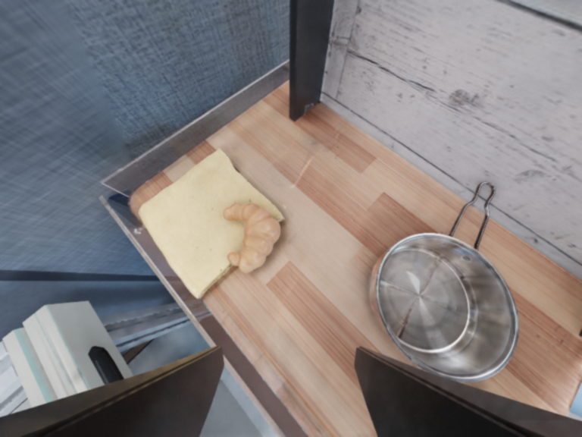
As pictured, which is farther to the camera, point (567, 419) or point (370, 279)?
point (370, 279)

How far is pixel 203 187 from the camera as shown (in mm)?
190

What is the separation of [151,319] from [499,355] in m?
0.433

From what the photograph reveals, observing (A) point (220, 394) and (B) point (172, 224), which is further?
(A) point (220, 394)

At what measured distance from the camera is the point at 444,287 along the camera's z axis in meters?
0.161

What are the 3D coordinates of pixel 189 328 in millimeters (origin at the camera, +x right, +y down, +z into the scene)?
(-246, 266, 447)

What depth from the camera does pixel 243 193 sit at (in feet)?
0.606

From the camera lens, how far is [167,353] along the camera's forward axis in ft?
1.415

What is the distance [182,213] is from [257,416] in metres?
0.476

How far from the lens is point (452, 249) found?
0.505 ft

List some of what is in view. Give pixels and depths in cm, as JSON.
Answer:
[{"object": "silver metal pan", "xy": [466, 297], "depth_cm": 15.7}, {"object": "croissant", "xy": [258, 218], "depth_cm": 15.7}, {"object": "yellow cloth", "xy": [204, 245], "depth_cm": 16.8}]

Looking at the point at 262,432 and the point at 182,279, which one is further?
the point at 262,432

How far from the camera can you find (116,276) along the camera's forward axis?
0.982ft

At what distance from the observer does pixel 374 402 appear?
0.210ft

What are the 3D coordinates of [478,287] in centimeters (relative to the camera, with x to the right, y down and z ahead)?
(15.4, 5.7, 15.1)

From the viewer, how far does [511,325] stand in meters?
0.127

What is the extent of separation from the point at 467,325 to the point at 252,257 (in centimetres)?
18.5

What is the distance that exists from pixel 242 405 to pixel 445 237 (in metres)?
0.516
